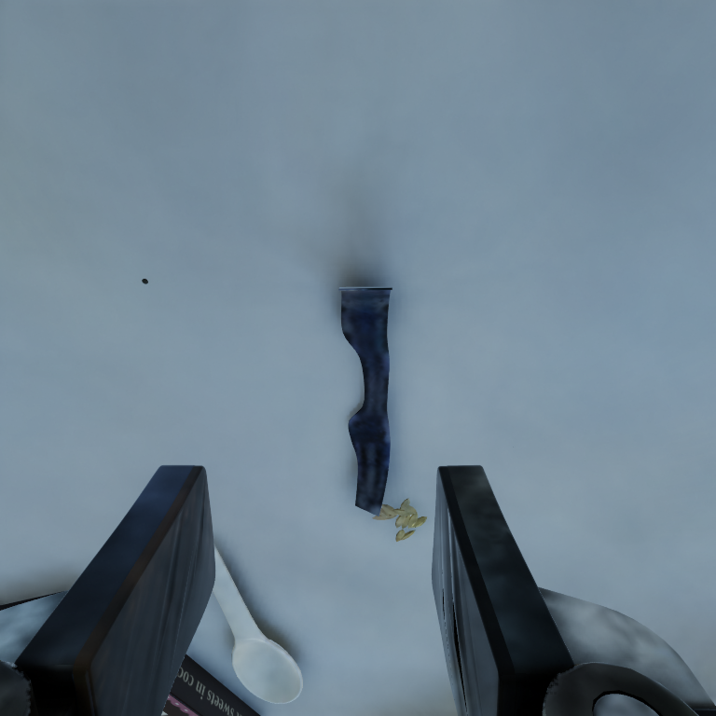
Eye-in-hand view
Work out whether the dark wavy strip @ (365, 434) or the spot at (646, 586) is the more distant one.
the spot at (646, 586)
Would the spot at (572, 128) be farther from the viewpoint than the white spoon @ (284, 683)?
no
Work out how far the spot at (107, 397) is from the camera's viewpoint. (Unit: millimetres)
about 163mm
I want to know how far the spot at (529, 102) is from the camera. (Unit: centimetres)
about 10.8cm
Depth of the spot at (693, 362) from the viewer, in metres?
about 0.144m
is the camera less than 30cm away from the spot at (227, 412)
yes
